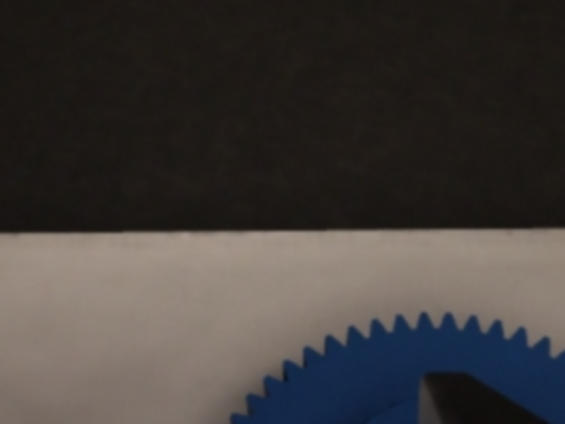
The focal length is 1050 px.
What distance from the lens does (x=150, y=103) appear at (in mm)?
174

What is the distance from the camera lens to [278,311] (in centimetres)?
14.8

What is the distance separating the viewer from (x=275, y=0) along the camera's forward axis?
0.185 metres

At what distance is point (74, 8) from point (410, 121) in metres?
0.062

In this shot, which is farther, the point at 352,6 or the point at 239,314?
the point at 352,6

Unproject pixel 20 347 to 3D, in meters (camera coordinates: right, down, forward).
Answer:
(-0.036, 0.019, 0.146)

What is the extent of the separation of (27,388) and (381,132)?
69 millimetres

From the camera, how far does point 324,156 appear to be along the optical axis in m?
0.169

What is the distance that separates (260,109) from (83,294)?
0.045 m

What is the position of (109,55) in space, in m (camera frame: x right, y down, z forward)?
(-0.029, -0.027, 0.180)

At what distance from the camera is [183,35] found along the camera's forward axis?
0.595ft

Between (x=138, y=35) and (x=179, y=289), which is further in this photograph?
(x=138, y=35)

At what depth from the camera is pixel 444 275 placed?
150mm

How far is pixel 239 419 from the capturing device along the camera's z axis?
0.130m

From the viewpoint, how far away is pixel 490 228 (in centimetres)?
16.2

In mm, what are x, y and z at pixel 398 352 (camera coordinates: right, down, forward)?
(15, 18, 134)

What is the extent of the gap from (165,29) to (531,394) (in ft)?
0.298

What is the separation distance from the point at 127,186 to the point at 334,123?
0.115ft

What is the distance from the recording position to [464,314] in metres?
0.147

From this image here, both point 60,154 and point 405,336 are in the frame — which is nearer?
point 405,336
